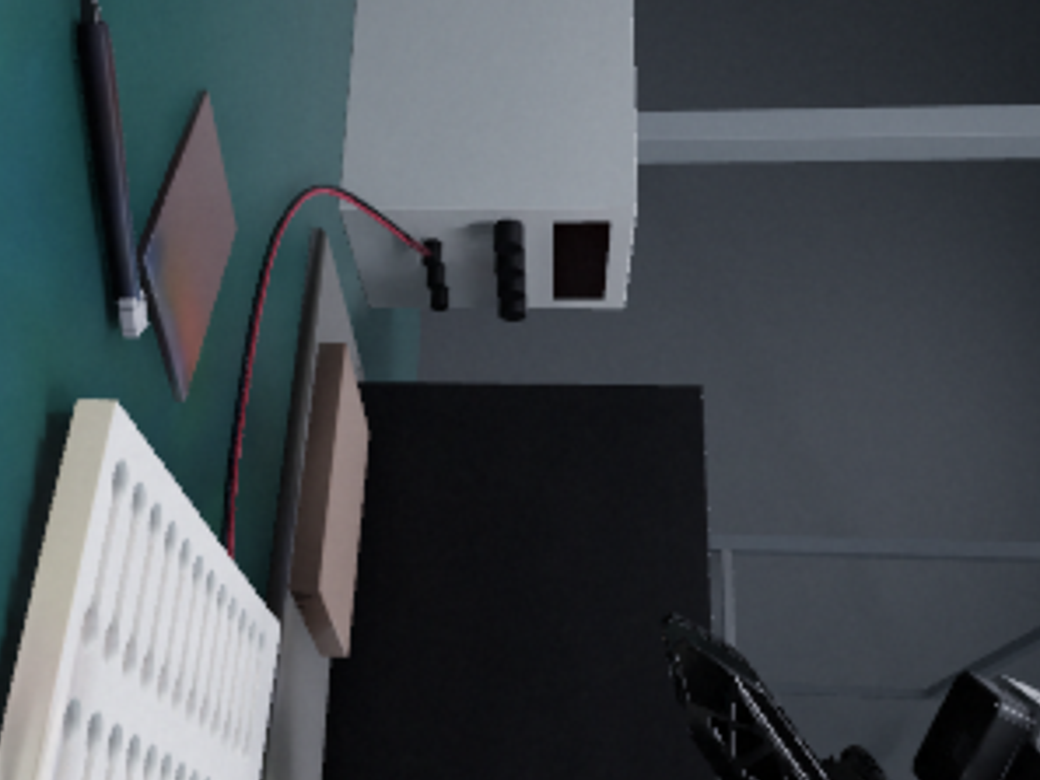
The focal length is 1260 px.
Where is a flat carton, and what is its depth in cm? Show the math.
Position in the image: (330, 442)
Edges: (315, 650), (344, 342)
Span in pixels = √((344 − 315)² + (650 − 342)²) = 309 px
Actual span ≈ 14.7 cm
Depth = focal length × actual span ÷ span in pixels = 1260 × 14.7 ÷ 309 = 59.9 cm
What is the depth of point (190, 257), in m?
0.409
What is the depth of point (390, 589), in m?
0.657
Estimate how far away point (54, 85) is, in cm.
30.7
